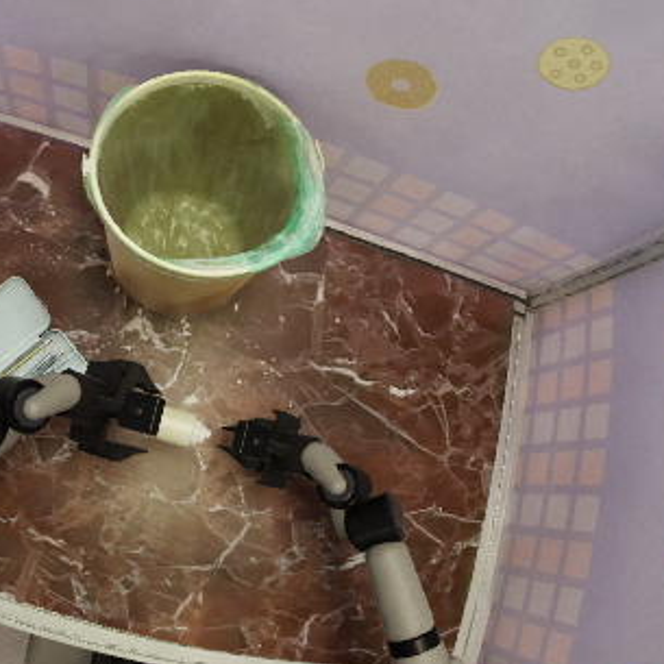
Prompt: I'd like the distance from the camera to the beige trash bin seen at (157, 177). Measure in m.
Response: 0.751

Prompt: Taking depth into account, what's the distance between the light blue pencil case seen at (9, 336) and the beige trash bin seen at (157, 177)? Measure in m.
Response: 0.316

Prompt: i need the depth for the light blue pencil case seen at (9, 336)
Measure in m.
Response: 0.670

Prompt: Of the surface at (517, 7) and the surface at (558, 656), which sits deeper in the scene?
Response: surface at (558, 656)

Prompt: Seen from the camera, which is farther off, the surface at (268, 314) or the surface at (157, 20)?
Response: surface at (268, 314)

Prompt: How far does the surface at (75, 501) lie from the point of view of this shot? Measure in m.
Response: 0.687

